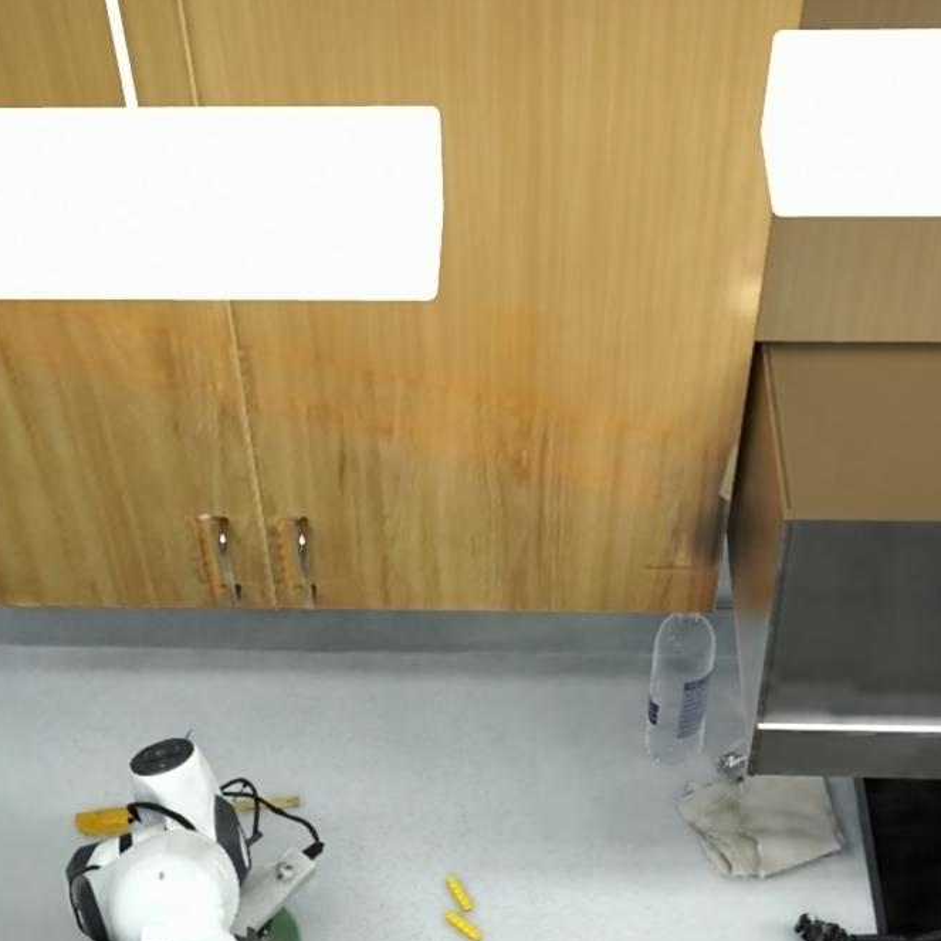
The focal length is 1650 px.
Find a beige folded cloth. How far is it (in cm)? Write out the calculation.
Position in the image: (788, 831)
Edges: (696, 838), (830, 800)
Span in the image = sqrt((830 - 696)^2 + (838 - 800)^2) = 139 px
True span: about 17.6 cm
Distance = focal length * true span / span in the image = 1650 * 17.6 / 139 = 208.9 cm
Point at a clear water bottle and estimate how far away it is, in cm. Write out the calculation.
Position in the image: (680, 652)
Edges: (650, 686), (708, 693)
Span in the image = sqrt((708 - 650)^2 + (693 - 686)^2) = 58 px
True span: about 7.2 cm
Distance = focal length * true span / span in the image = 1650 * 7.2 / 58 = 204.8 cm
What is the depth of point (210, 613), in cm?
226.0
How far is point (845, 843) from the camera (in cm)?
206.9
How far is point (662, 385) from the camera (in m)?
1.460
